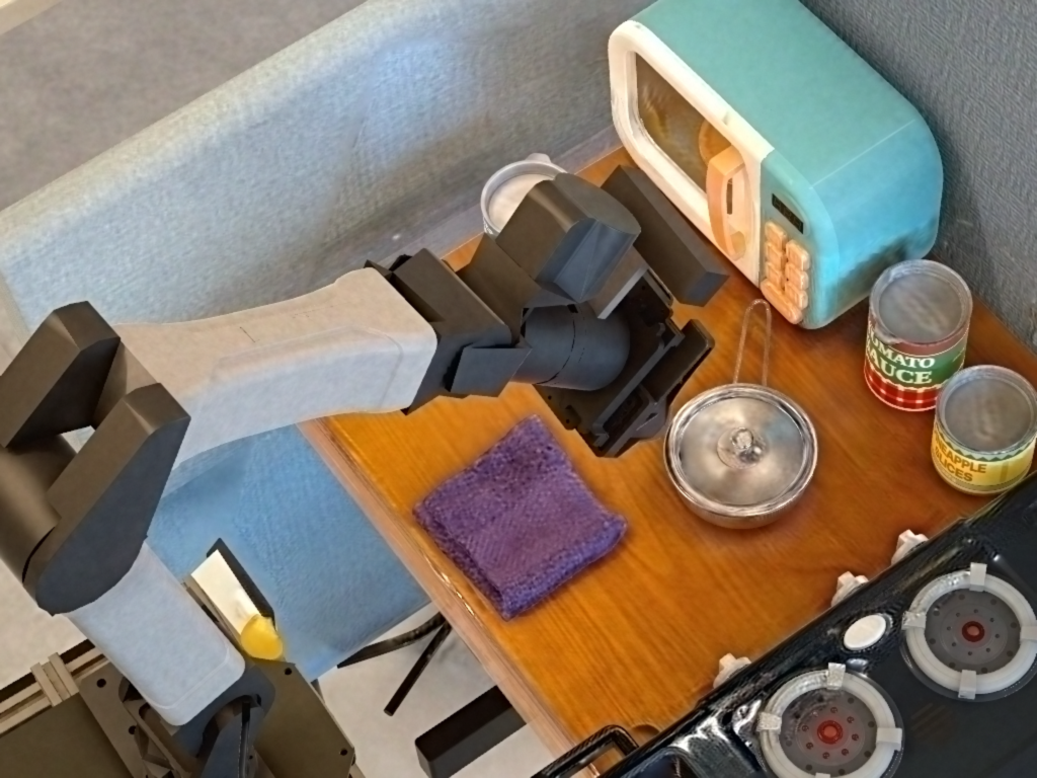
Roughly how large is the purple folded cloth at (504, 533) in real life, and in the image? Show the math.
Physical size ~ 10.1 cm
Opposite edges: (460, 571), (577, 473)
Apparent size = sqrt((577 - 460)**2 + (571 - 473)**2) = 153 px
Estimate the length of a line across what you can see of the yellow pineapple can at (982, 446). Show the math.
Physical size ~ 8.5 cm
Opposite edges: (977, 495), (992, 364)
Apparent size = sqrt((992 - 977)**2 + (495 - 364)**2) = 132 px
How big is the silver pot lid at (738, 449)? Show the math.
Physical size ~ 9.8 cm
Opposite edges: (665, 449), (818, 449)
Apparent size = 818 - 665 = 153 px
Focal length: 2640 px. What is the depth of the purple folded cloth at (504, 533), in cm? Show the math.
Distance from the camera = focal length * physical size / apparent size = 2640 * 10.1 / 153 = 174.3 cm
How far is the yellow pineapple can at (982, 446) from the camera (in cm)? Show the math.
Distance from the camera = focal length * physical size / apparent size = 2640 * 8.5 / 132 = 170.0 cm
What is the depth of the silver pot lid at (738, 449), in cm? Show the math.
Distance from the camera = focal length * physical size / apparent size = 2640 * 9.8 / 153 = 169.1 cm
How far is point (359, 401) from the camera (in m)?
1.391
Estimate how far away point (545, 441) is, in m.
1.741
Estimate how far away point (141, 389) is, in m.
1.259
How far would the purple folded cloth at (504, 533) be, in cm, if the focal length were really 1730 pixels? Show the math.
Distance from the camera = focal length * physical size / apparent size = 1730 * 10.1 / 153 = 114.2 cm
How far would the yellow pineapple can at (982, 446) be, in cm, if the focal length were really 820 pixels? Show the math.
Distance from the camera = focal length * physical size / apparent size = 820 * 8.5 / 132 = 52.8 cm
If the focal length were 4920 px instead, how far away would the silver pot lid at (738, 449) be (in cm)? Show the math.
Distance from the camera = focal length * physical size / apparent size = 4920 * 9.8 / 153 = 315.1 cm
